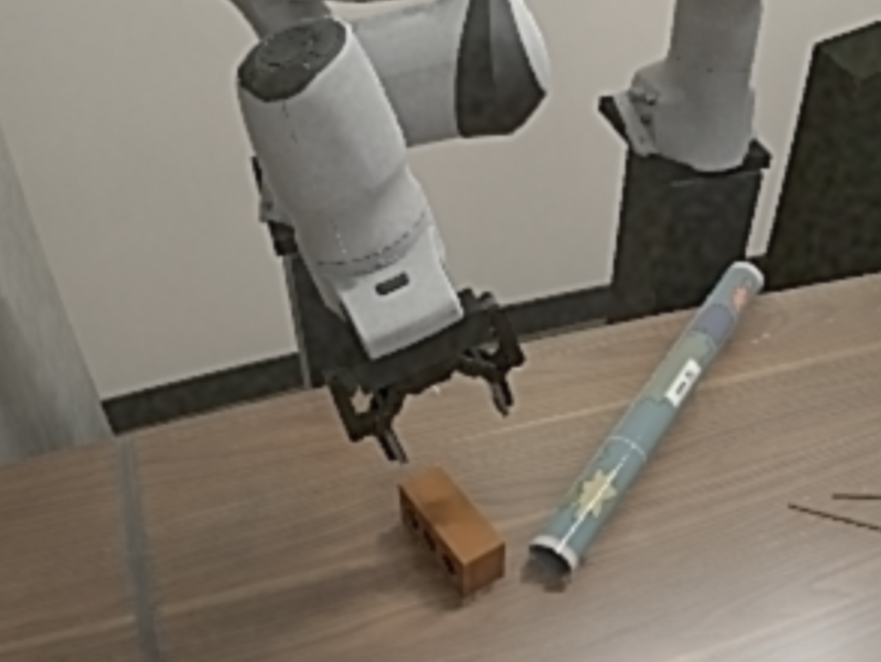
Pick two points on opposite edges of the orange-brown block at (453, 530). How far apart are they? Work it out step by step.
Real size ~ 11.1 cm
Endpoints: (411, 478), (492, 580)
Size in the image = sqrt((492 - 411)**2 + (580 - 478)**2) = 130 px
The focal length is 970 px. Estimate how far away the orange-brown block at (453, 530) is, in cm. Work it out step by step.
Depth = focal length * real size / size in the image = 970 * 11.1 / 130 = 82.8 cm
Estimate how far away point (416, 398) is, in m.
0.959
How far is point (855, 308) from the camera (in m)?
1.068
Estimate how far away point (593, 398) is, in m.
0.964
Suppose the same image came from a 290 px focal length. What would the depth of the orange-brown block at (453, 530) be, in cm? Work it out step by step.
Depth = focal length * real size / size in the image = 290 * 11.1 / 130 = 24.8 cm
